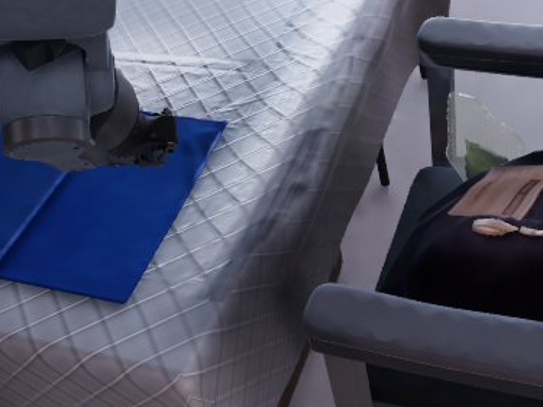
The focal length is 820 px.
If I'm looking through this camera, how far away is the blue towel at (106, 262) in millimetres? Just the number.
909
Depth-wise, which is further back, the spot at pixel (51, 47) or the spot at pixel (455, 223)?
spot at pixel (455, 223)
quick q: the flat brown rectangle at (498, 184) under 2000 mm from the cam? Write 1 for yes and 0 for no.
1
Check whether the distance from the camera to the spot at pixel (132, 329) exceeds 1000 mm. Write 1 for yes and 0 for no.
0
Estimate depth: the spot at pixel (323, 100). Use millimetres. Just the number.
1047
Is the gap between the camera and the spot at pixel (162, 83) smaller than 800 mm? Write 1 for yes and 0 for no.
0
Depth of the spot at pixel (188, 39) from the viewer in millimetres? Just the number.
1200
For the log: distance between the spot at pixel (455, 223) and the blue towel at (106, 262) in millimetres? Just the number.
416
